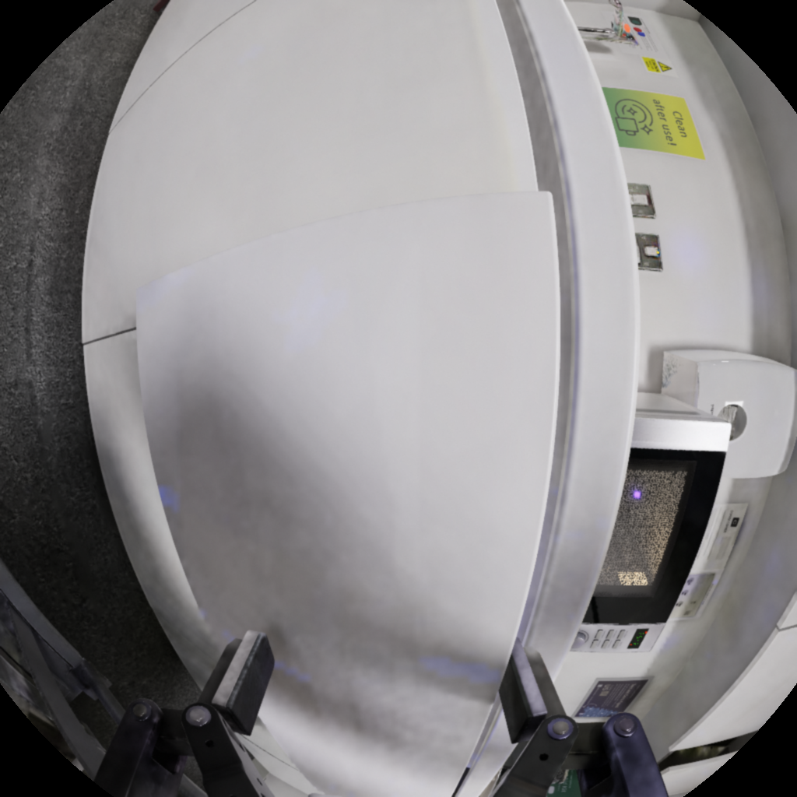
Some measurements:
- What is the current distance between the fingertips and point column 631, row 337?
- My estimate: 17.5 cm.
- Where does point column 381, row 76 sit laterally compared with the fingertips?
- Should be 0.6 cm to the left.
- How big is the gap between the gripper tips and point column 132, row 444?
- roughly 44.4 cm
